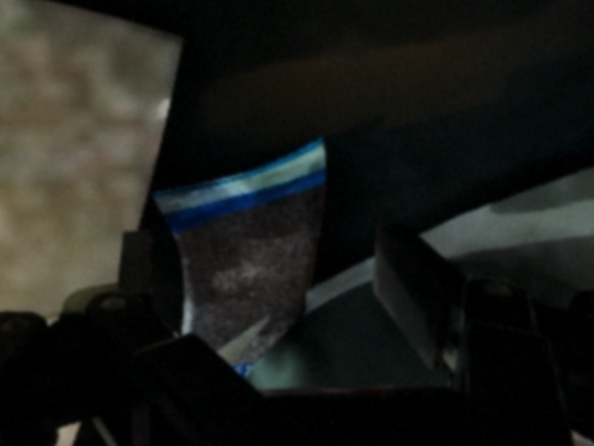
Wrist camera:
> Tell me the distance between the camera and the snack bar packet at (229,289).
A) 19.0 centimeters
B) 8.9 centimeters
A) 19.0 centimeters
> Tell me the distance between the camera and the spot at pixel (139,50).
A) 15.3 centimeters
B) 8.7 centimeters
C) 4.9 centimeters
A) 15.3 centimeters
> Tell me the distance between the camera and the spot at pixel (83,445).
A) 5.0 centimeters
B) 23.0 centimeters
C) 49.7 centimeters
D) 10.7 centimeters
B) 23.0 centimeters
